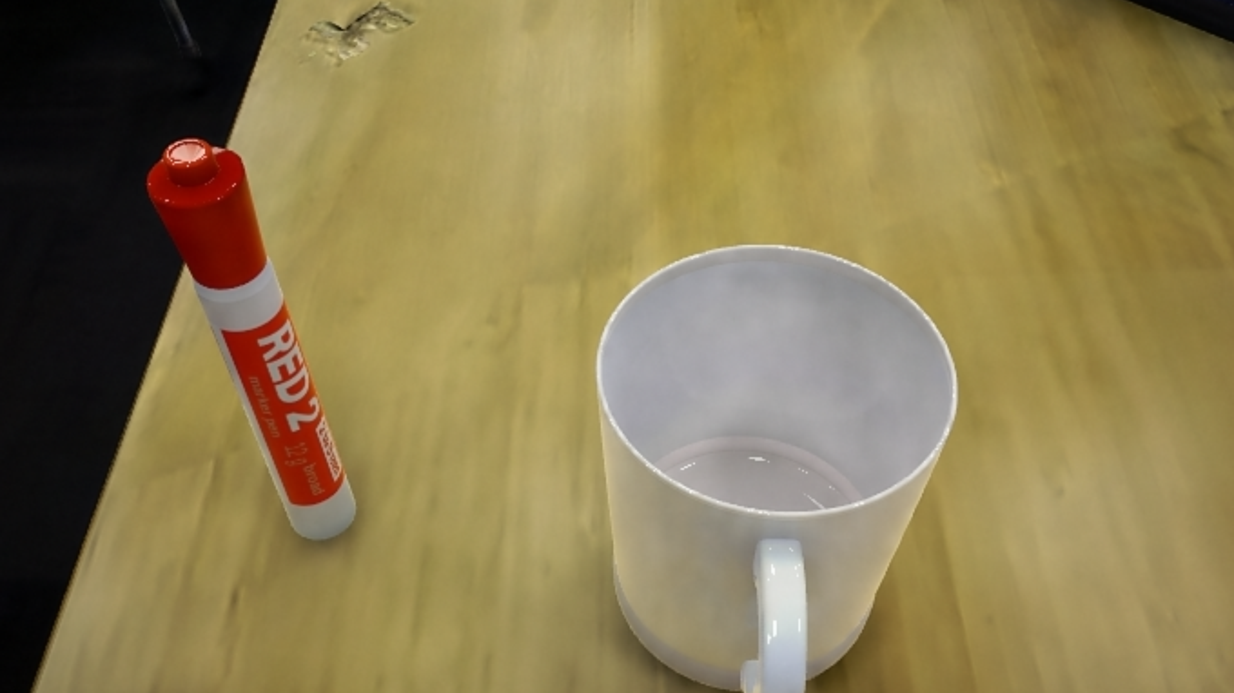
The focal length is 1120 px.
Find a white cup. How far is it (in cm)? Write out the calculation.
Location: (813, 434)
Edges: (655, 656), (832, 256)
Size in pixels = √((832 − 655)² + (656 − 256)²) = 437 px
True size ≈ 10.2 cm
Depth = focal length × true size / size in pixels = 1120 × 10.2 / 437 = 26.1 cm
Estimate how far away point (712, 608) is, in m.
0.24
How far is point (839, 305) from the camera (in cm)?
25.4
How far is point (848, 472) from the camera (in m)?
0.28
